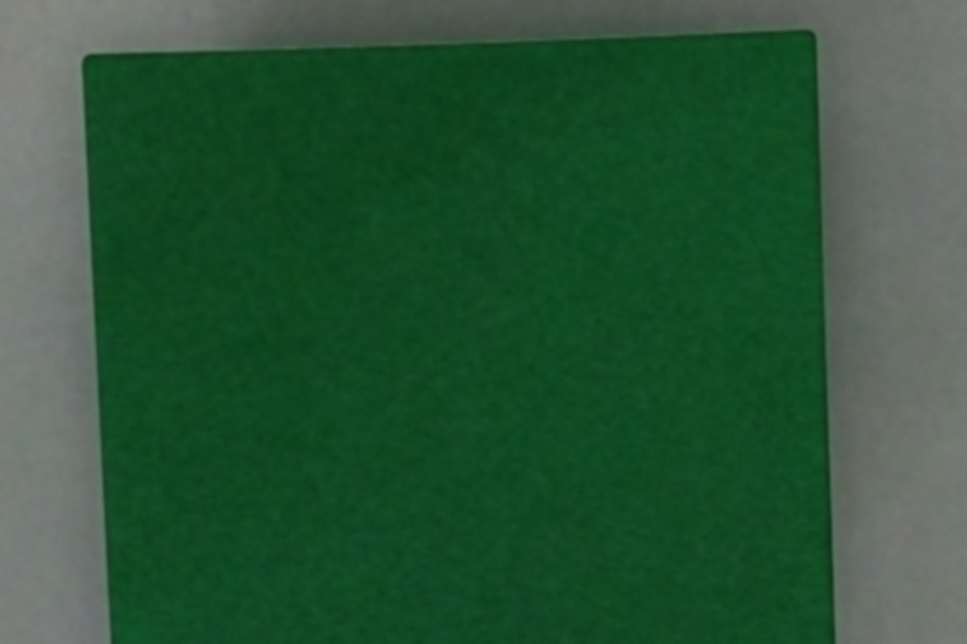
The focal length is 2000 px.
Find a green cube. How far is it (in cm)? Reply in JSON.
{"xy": [510, 354], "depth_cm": 13.6}
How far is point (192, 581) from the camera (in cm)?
13.6
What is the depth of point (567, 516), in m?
0.137
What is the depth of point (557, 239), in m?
0.136
